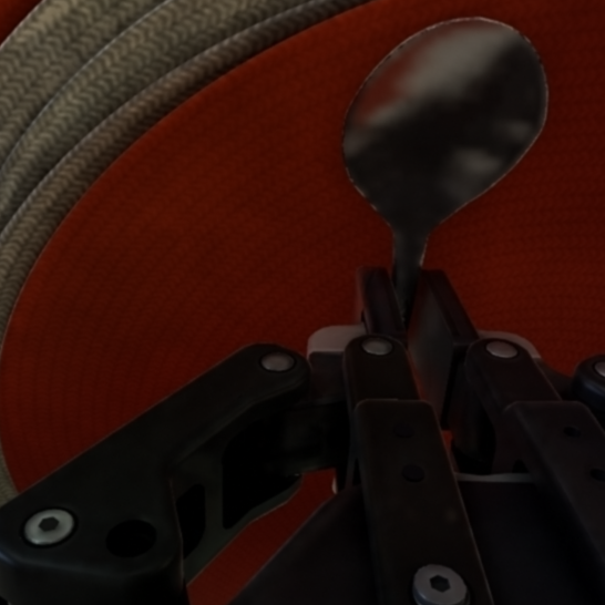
Input: From this vantage point, how far off is the silver spoon at (453, 125)?
Output: approximately 13.8 centimetres
Input: From this vantage point, how far off is point (342, 61)?
Output: approximately 16.6 centimetres
Input: From this vantage point, how far off is point (41, 372)?
Output: approximately 23.2 centimetres
Input: From this vantage point, how far off is point (228, 398)?
Output: approximately 11.2 centimetres
Input: From this vantage point, how far off is point (254, 311)?
Output: approximately 22.2 centimetres
Input: From this vantage point, how far off is point (492, 402)?
Output: approximately 11.6 centimetres
Input: Please tell me the depth of point (463, 293) as seen from the camera.
Output: approximately 22.0 centimetres
